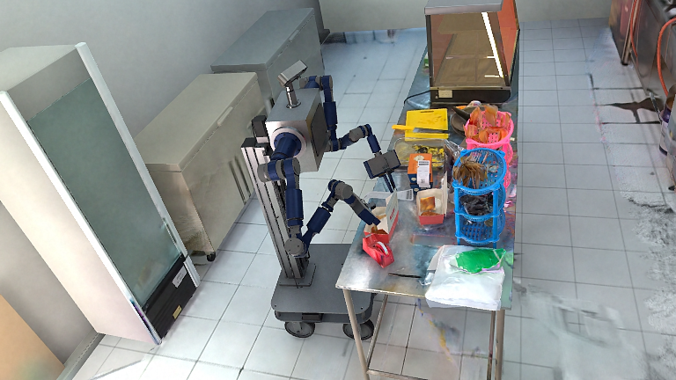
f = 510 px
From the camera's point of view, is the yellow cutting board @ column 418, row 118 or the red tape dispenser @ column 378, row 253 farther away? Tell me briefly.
I think the yellow cutting board.
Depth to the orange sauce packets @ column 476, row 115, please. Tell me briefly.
235 cm.
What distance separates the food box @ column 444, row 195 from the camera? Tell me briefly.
Roughly 235 cm from the viewpoint.
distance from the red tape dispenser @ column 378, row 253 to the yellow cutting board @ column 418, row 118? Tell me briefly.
It's about 121 cm.
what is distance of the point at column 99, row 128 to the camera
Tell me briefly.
252 cm or so.
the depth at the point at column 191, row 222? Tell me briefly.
331 cm or so.
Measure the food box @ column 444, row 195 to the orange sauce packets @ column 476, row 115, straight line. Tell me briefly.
I get 40 cm.
